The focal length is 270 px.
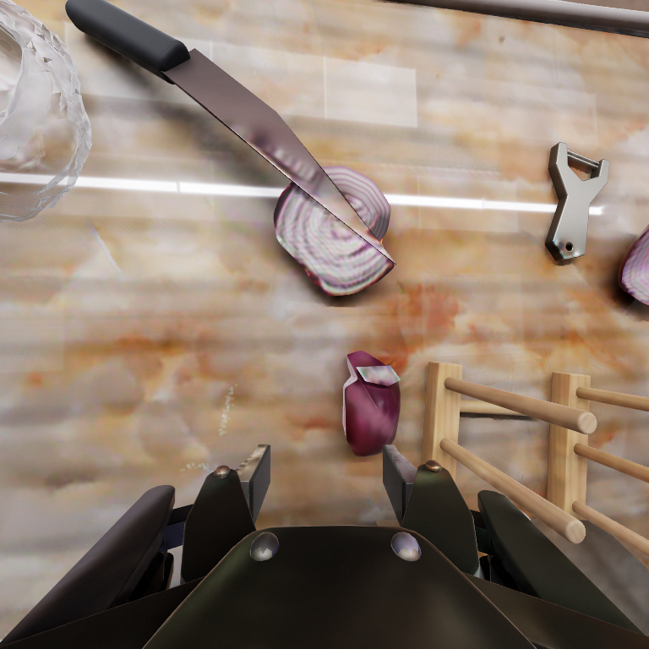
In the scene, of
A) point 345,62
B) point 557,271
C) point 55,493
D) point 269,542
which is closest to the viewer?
point 269,542

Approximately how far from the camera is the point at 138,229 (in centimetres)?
18.2

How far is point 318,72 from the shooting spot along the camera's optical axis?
0.206m

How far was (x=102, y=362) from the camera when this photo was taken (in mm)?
175

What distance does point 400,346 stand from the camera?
20.7 centimetres

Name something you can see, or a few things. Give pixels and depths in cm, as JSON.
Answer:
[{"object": "wooden rack", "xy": [566, 497], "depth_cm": 20.6}, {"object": "metal peeler", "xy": [576, 210], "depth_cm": 22.7}, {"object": "kitchen knife", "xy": [204, 76], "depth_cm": 16.2}]

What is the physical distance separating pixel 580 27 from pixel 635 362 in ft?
1.057

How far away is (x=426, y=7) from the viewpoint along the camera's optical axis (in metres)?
0.222

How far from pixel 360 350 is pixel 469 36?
0.923ft

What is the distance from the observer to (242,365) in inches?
7.42

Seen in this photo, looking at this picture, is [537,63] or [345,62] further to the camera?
[537,63]

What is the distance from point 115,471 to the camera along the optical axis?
0.174 metres

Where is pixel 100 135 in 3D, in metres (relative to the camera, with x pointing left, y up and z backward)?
(0.150, 0.127, -0.181)

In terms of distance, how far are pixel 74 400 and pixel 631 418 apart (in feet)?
1.435

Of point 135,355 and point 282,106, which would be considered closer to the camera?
point 135,355

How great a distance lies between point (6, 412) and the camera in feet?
0.544

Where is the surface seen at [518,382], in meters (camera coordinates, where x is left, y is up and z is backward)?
(-0.160, -0.048, -0.221)

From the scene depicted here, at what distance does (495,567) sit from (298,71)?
301 millimetres
